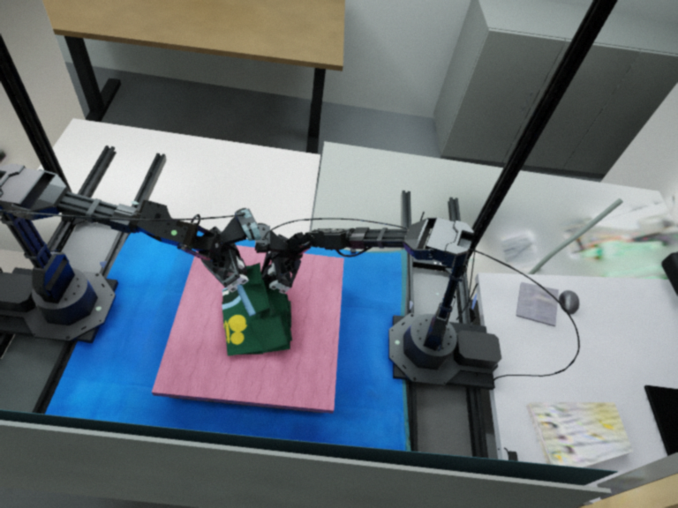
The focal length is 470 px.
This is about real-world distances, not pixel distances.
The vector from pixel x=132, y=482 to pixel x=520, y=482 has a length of 676mm.
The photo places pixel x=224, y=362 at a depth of 1113mm.
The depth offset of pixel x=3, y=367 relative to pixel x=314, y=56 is -1037mm.
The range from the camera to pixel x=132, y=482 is 867mm.
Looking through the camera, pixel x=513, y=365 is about 1299mm away.
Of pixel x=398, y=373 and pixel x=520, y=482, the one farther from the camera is pixel x=398, y=373.
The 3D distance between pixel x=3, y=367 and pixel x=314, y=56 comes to 1732mm.
